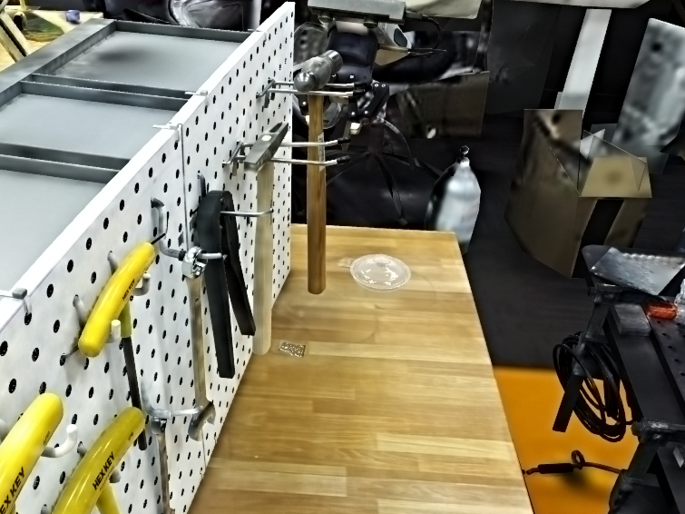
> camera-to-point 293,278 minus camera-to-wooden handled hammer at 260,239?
34.8 centimetres
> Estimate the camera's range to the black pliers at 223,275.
65.4 centimetres
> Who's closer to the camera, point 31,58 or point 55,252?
point 55,252
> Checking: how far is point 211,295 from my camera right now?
65.6 centimetres
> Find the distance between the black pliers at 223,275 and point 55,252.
26.6 centimetres
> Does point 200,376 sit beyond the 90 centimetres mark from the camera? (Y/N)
N
